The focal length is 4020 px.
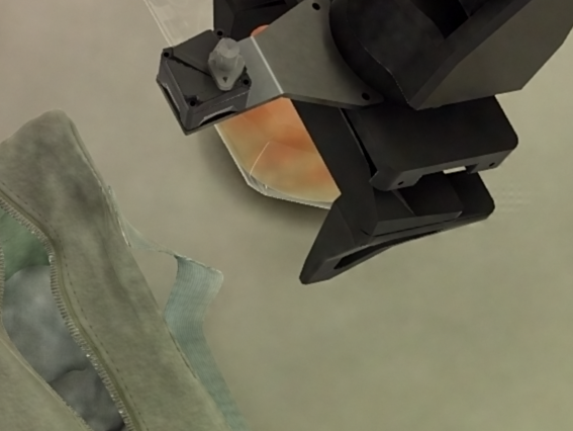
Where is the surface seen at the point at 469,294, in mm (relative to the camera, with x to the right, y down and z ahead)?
(77, 33, 1694)

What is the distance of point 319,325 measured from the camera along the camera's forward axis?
5.539 ft

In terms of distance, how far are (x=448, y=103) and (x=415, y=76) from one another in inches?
0.87

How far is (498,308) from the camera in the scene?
1.692 meters

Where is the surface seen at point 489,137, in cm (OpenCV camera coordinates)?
(7.5, -2.9, 147.8)

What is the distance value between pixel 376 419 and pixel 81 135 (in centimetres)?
17.9

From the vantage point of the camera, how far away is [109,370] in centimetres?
153.1

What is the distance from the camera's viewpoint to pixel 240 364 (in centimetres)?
168.1

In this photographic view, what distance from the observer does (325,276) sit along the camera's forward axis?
1533 mm

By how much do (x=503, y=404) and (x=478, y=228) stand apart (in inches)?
3.13

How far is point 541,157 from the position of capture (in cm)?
171.9

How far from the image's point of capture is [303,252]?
170.1 centimetres

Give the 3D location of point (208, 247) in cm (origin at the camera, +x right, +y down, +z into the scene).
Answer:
(-3.3, 1.3, 170.1)

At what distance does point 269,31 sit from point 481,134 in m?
0.090

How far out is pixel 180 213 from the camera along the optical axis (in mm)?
1707

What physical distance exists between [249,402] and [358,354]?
5.0cm

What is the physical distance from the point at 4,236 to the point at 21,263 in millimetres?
30

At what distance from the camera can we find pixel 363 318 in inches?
66.53
